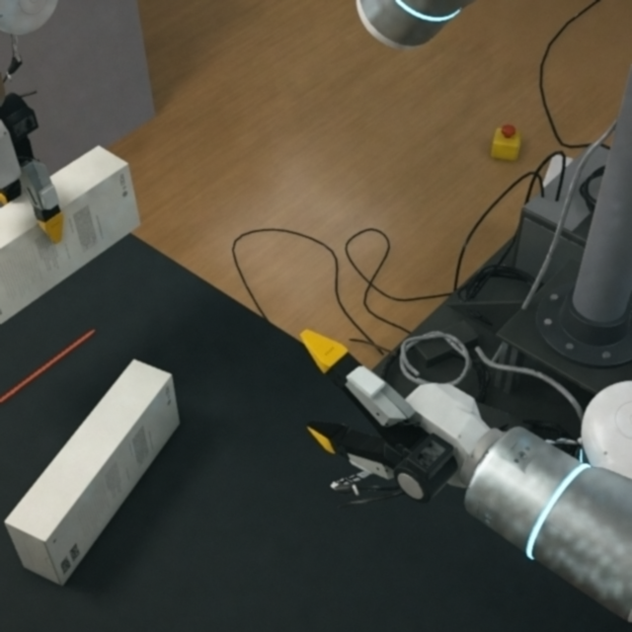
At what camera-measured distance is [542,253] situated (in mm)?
2324

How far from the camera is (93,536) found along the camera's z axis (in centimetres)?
130.3

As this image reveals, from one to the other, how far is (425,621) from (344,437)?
0.308 m

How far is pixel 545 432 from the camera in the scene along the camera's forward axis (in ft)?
6.955

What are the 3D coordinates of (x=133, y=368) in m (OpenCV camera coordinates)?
(-0.244, 0.071, 1.361)

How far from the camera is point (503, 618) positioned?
1.234 m

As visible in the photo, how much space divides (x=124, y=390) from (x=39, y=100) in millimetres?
1645

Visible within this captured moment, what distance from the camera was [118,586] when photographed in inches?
50.01

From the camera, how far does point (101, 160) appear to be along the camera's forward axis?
1.356 meters

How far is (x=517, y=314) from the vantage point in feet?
6.912

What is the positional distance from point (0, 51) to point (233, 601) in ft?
5.932

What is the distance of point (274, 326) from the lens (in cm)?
155.9

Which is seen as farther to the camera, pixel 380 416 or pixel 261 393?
pixel 261 393

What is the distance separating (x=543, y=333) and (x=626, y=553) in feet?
3.966

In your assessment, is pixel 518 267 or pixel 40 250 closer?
pixel 40 250

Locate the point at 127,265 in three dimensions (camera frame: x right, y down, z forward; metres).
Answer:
(-0.306, -0.083, 1.653)
